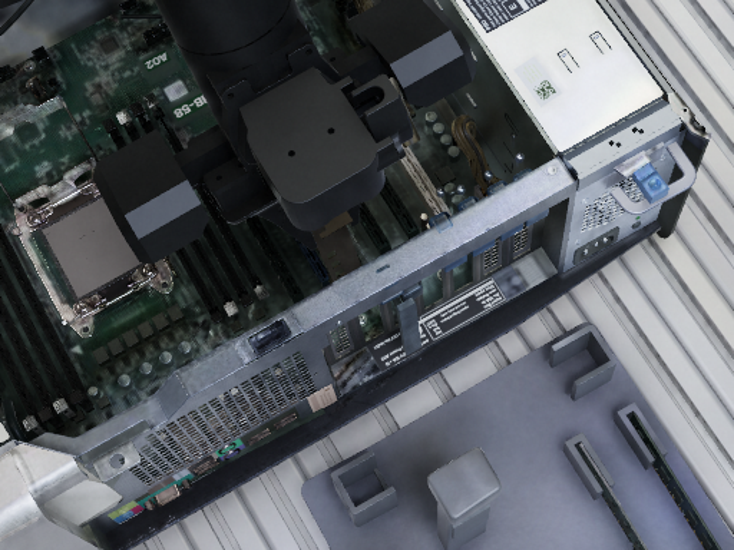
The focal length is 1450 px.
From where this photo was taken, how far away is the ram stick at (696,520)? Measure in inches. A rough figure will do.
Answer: 33 in
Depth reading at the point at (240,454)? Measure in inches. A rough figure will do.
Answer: 34 in
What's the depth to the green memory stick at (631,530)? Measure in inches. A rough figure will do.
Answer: 33 in
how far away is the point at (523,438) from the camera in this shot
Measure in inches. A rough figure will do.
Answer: 34 in
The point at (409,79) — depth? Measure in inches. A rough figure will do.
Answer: 27 in
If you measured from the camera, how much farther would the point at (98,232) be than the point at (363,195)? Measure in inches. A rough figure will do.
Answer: 11 in
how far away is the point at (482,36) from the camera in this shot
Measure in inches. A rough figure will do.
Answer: 31 in
